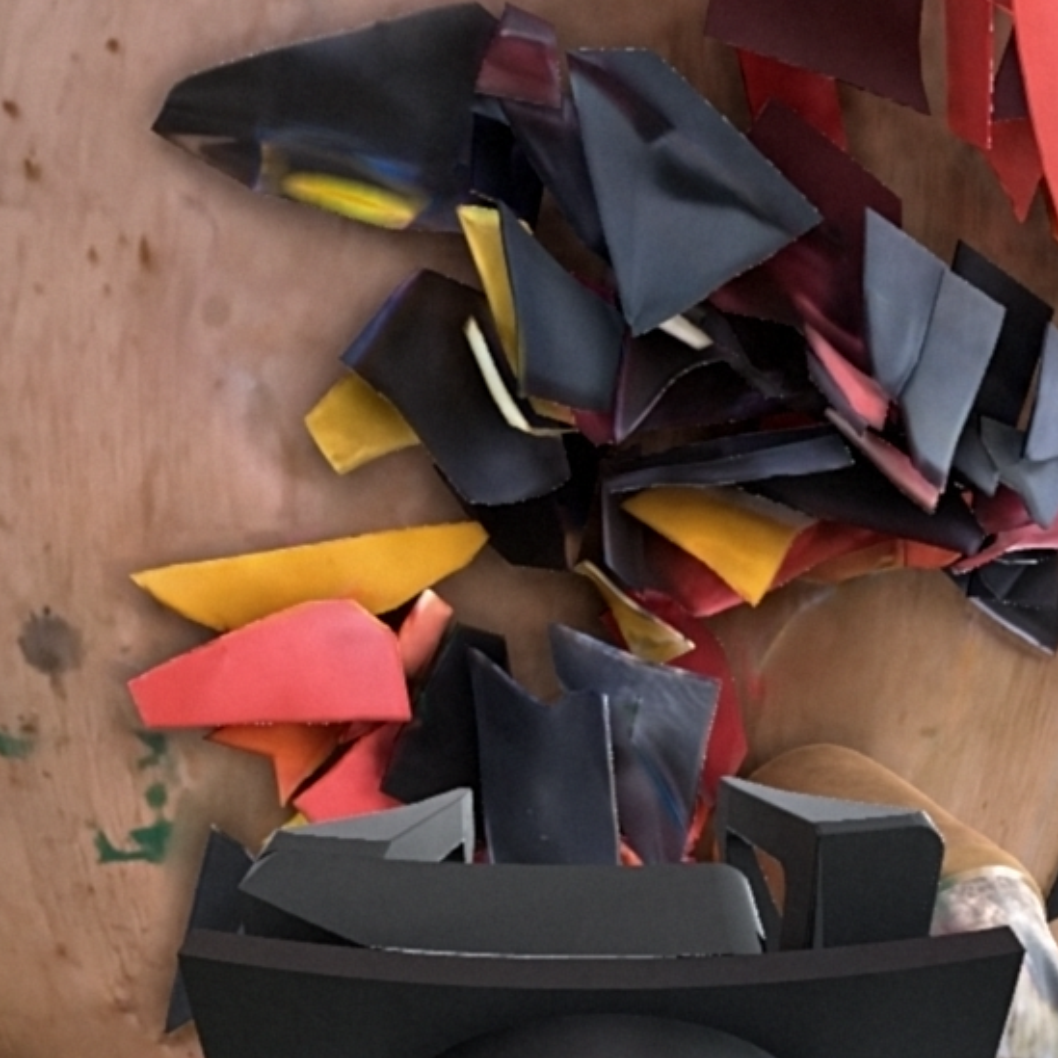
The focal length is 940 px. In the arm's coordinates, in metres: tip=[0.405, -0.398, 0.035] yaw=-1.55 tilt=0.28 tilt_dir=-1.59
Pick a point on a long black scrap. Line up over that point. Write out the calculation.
Long black scrap: at (550, 783)
Spot straight below the gripper: (560, 756)
Gap right in the image ≈ -0.002 m
Gap up in the image ≈ -0.007 m
Image right, in the arm's axes = (cos(yaw), sin(yaw)) = (cos(-1.55), sin(-1.55)) = (0.021, -1.000)
Image up, in the arm's axes = (-sin(yaw), cos(yaw)) = (1.000, 0.021)
Move = gap right * image right + gap up * image up = -0.002 * (0.021, -1.000) + (-0.007) * (1.000, 0.021) = (-0.007, 0.002) m
Goal = tip + move = (0.405, -0.398) + (-0.007, 0.002) = (0.398, -0.396) m
Length of the move = sqrt((-0.007)^2 + 0.002^2) = 0.007 m
Lined up before the move (within 0.02 m)? 0.007 < 0.02, so yes
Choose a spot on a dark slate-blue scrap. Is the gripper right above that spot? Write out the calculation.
Dark slate-blue scrap: at (675, 212)
Spot straight below the gripper: (560, 756)
Gap right in the image ≈ 0.025 m
Gap up in the image ≈ 0.133 m
Image right, in the arm's axes = (cos(yaw), sin(yaw)) = (cos(-1.55), sin(-1.55)) = (0.021, -1.000)
Image up, in the arm's axes = (-sin(yaw), cos(yaw)) = (1.000, 0.021)
Move = gap right * image right + gap up * image up = 0.025 * (0.021, -1.000) + 0.133 * (1.000, 0.021) = (0.134, -0.022) m
Goal = tip + move = (0.405, -0.398) + (0.134, -0.022) = (0.539, -0.420) m
Length of the move = sqrt(0.134^2 + (-0.022)^2) = 0.136 m
Lined up (within 0.02 m)? 0.136 >= 0.02, so no
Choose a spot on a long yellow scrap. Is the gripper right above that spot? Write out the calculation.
Long yellow scrap: at (388, 573)
Spot straight below the gripper: (560, 756)
Gap right in the image ≈ -0.039 m
Gap up in the image ≈ 0.047 m
Image right, in the arm's axes = (cos(yaw), sin(yaw)) = (cos(-1.55), sin(-1.55)) = (0.021, -1.000)
Image up, in the arm's axes = (-sin(yaw), cos(yaw)) = (1.000, 0.021)
Move = gap right * image right + gap up * image up = -0.039 * (0.021, -1.000) + 0.047 * (1.000, 0.021) = (0.046, 0.040) m
Goal = tip + move = (0.405, -0.398) + (0.046, 0.040) = (0.451, -0.358) m
Length of the move = sqrt(0.046^2 + 0.040^2) = 0.061 m
Lined up (within 0.02 m)? 0.061 >= 0.02, so no
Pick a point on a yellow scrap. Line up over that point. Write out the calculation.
Yellow scrap: at (737, 534)
Spot straight below the gripper: (560, 756)
Gap right in the image ≈ 0.048 m
Gap up in the image ≈ 0.054 m
Image right, in the arm's axes = (cos(yaw), sin(yaw)) = (cos(-1.55), sin(-1.55)) = (0.021, -1.000)
Image up, in the arm's axes = (-sin(yaw), cos(yaw)) = (1.000, 0.021)
Move = gap right * image right + gap up * image up = 0.048 * (0.021, -1.000) + 0.054 * (1.000, 0.021) = (0.055, -0.047) m
Goal = tip + move = (0.405, -0.398) + (0.055, -0.047) = (0.460, -0.445) m
Length of the move = sqrt(0.055^2 + (-0.047)^2) = 0.072 m
Lined up before the move (within 0.02 m)? 0.072 >= 0.02, so no
